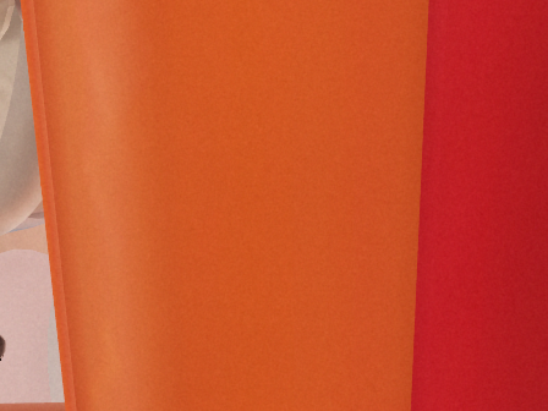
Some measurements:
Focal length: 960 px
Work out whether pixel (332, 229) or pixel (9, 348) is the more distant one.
pixel (9, 348)
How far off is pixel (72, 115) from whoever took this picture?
9.3 cm
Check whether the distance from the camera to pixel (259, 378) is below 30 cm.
yes
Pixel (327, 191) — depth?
11.7 cm
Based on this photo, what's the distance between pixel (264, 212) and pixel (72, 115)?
2.7 cm
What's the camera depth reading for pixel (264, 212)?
11.1 cm
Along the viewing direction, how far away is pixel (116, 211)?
9.8 cm
